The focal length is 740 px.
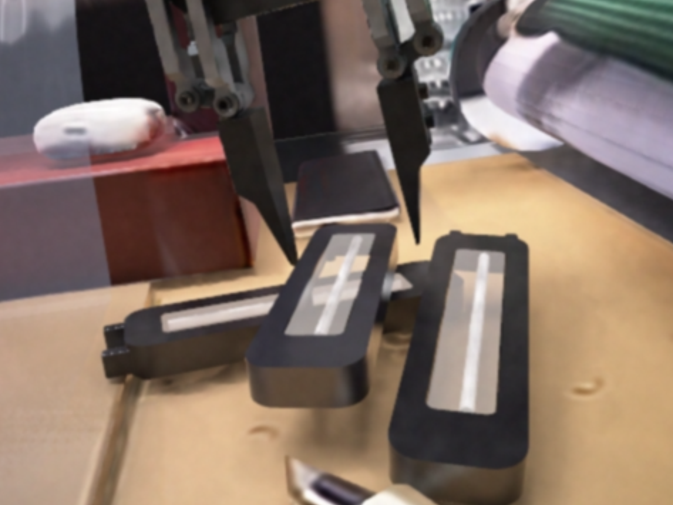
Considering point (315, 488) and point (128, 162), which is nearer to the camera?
point (315, 488)

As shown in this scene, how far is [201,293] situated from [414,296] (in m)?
0.103

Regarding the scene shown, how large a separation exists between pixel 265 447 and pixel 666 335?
0.127 m

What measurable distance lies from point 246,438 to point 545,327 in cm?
10.4

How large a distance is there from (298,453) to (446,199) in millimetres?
224

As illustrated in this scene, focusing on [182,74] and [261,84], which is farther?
[261,84]

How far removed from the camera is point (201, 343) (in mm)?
231

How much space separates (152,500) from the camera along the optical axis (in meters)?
0.182

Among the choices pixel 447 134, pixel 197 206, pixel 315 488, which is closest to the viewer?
pixel 315 488

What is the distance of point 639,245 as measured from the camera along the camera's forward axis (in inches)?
11.70

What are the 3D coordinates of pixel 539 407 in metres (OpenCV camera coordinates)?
(0.055, 0.042, 0.199)

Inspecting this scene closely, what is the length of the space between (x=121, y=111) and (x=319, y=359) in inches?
7.40

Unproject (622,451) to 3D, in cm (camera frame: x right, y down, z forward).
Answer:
(6.9, 4.8, 17.7)

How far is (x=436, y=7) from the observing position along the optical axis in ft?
1.627

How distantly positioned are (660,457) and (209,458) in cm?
11.2

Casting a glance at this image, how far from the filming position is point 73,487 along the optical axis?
7.18 inches

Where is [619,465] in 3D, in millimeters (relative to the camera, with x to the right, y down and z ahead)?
(66, 50, 172)

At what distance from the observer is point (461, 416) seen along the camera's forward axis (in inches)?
6.80

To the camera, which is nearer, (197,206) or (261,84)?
(197,206)

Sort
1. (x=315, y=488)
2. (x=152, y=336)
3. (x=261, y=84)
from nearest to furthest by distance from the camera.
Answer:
(x=315, y=488) < (x=152, y=336) < (x=261, y=84)

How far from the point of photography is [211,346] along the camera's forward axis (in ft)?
0.762

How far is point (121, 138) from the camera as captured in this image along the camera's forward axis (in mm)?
321

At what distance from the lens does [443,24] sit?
49.9 centimetres
